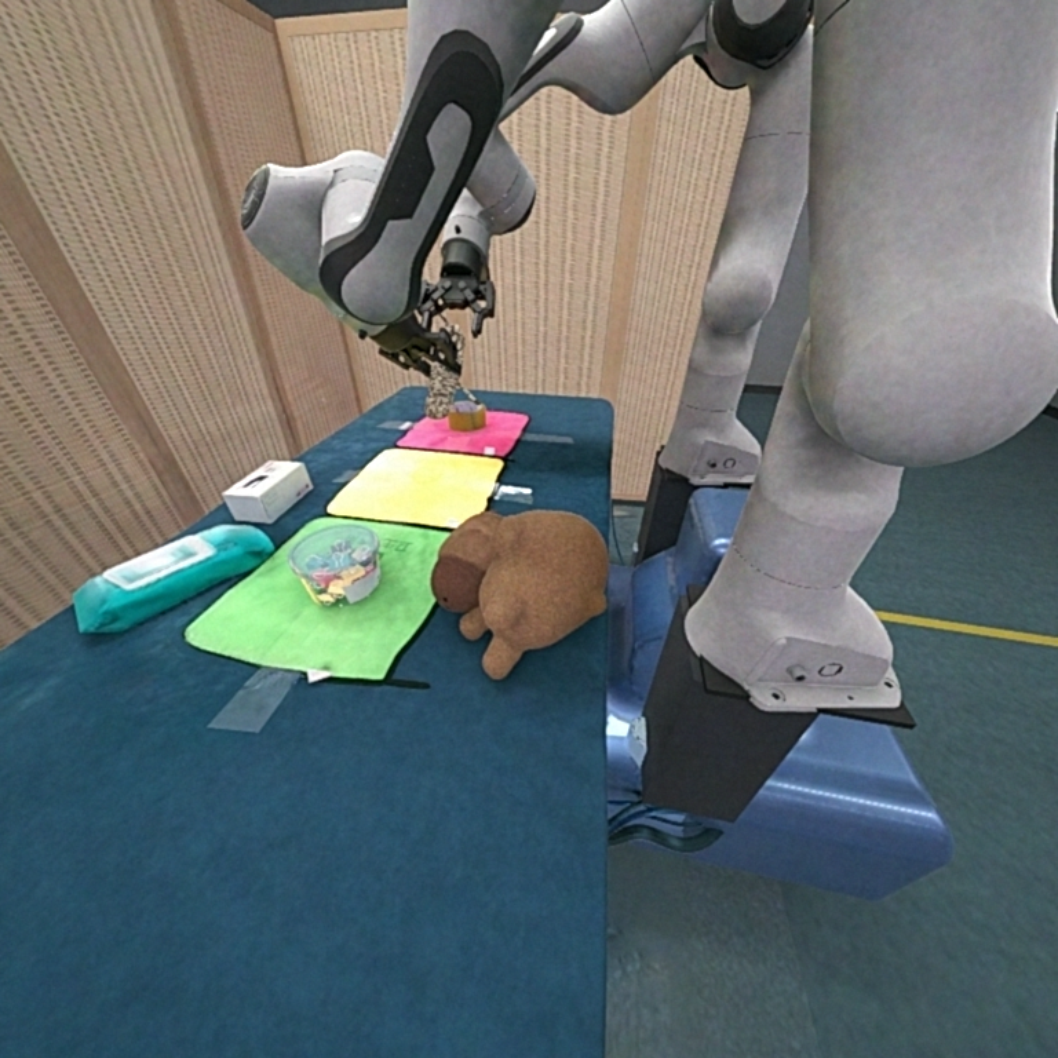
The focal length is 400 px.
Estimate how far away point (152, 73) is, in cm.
92.5
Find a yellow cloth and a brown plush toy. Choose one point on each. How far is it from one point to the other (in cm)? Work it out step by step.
Yellow cloth: at (390, 484), depth: about 80.3 cm
Brown plush toy: at (517, 598), depth: about 40.2 cm
Gap in the image plane: about 31.1 cm
Depth gap = 80.3 - 40.2 = 40.1 cm
Distance = sqrt(gap in the image plane^2 + depth gap^2) = sqrt(31.1^2 + 40.1^2) = 50.7 cm
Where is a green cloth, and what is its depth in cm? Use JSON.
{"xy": [369, 639], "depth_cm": 48.7}
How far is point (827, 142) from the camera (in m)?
0.245
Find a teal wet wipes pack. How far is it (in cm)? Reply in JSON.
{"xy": [174, 575], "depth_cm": 52.8}
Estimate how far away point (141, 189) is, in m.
0.908
